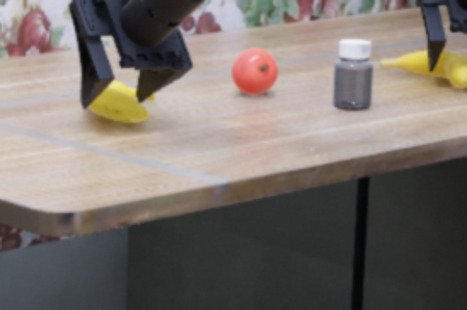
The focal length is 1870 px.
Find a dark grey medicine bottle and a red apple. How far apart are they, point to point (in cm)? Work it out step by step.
Dark grey medicine bottle: at (346, 77), depth ≈ 222.3 cm
Red apple: at (263, 74), depth ≈ 230.4 cm
Gap across the image ≈ 9.0 cm
Depth gap = 230.4 - 222.3 = 8.1 cm
Straight-line distance = √(gap across the image² + depth gap²) = √(9.0² + 8.1²) = 12.1 cm
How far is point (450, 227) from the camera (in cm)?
324.7
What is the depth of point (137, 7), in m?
2.034
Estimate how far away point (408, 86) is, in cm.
240.4
